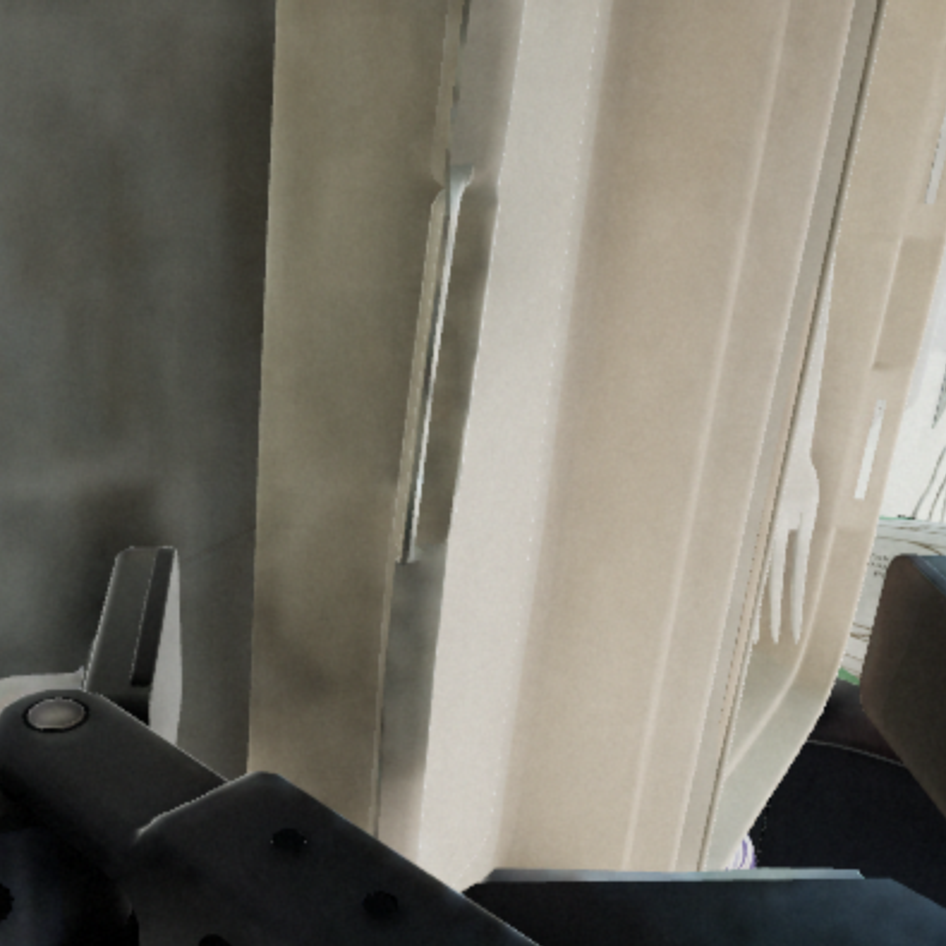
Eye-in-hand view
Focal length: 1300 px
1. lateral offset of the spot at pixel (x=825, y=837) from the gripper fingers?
Best guess: 180mm right.
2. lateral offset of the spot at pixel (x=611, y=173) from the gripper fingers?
Best guess: 25mm right.
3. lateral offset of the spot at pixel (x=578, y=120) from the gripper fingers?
Best guess: 15mm right.
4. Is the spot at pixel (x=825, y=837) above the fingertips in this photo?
No.
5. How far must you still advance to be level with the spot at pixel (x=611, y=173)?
69mm or so.
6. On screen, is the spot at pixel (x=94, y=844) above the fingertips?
No.
